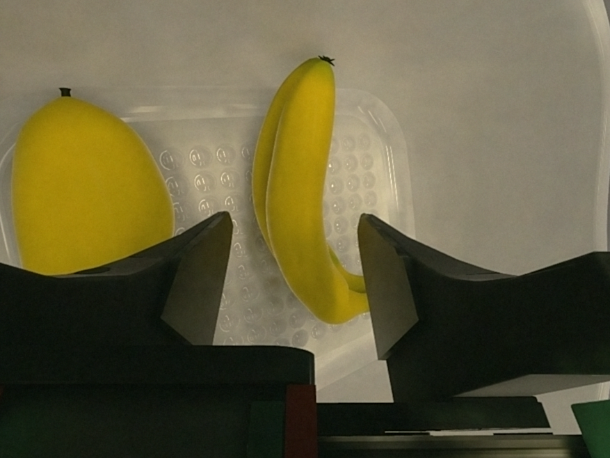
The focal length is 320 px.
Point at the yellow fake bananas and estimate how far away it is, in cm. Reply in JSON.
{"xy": [280, 165], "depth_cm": 15.7}
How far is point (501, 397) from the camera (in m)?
0.072
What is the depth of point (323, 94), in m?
0.151
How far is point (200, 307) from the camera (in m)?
0.109
